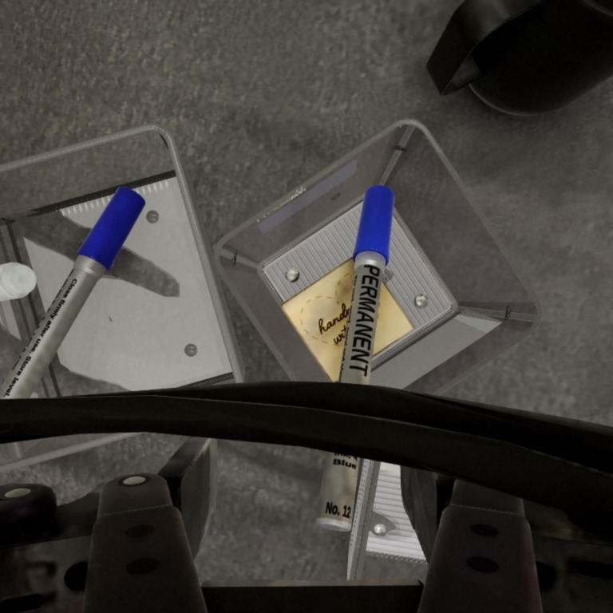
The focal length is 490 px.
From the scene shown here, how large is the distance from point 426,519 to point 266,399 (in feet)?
0.255

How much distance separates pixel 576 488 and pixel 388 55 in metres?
0.284

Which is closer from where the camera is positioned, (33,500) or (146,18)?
(33,500)

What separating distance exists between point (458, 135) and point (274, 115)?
102 millimetres

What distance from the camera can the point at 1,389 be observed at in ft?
0.723

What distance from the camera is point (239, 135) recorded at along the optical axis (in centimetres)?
27.3

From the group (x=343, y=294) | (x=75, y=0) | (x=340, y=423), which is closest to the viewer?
(x=340, y=423)

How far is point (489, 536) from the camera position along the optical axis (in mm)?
63

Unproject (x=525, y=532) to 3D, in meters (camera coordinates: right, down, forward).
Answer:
(0.029, 0.030, 0.065)

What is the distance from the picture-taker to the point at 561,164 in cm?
27.5

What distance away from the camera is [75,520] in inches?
3.44

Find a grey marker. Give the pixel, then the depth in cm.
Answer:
[360,341], 20.6 cm

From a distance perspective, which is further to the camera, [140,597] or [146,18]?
[146,18]

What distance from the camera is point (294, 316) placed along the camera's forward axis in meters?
0.248

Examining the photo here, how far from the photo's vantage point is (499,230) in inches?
10.87

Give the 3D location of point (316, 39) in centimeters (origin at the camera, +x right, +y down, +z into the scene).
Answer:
(0.5, -14.7, 27.1)

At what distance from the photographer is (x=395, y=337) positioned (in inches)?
9.77

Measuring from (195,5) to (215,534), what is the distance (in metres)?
0.291
